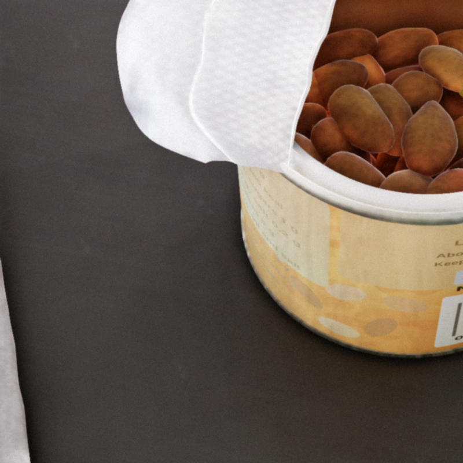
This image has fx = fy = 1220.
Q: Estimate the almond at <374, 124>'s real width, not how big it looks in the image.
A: Something like 1.1 centimetres.
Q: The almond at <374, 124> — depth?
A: Depth: 28.0 centimetres.
